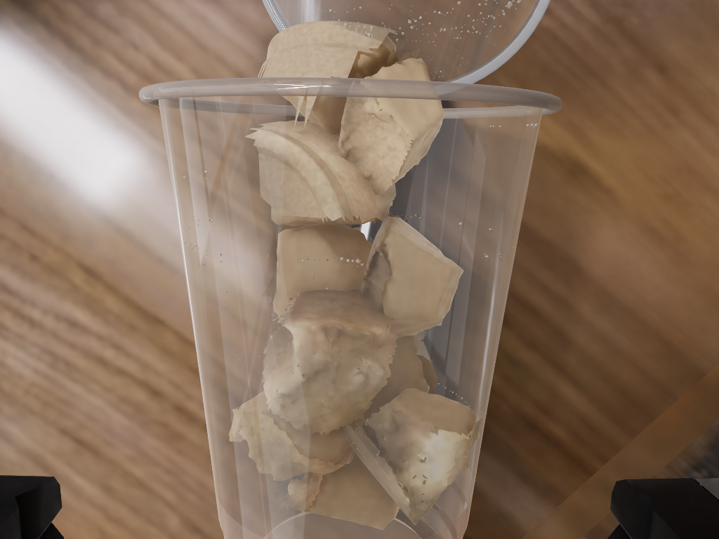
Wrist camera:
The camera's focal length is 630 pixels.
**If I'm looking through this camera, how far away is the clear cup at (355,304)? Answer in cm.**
Roughly 11.7 cm.

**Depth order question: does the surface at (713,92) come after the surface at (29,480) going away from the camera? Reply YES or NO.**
YES.

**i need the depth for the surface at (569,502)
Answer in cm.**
Roughly 20.5 cm.

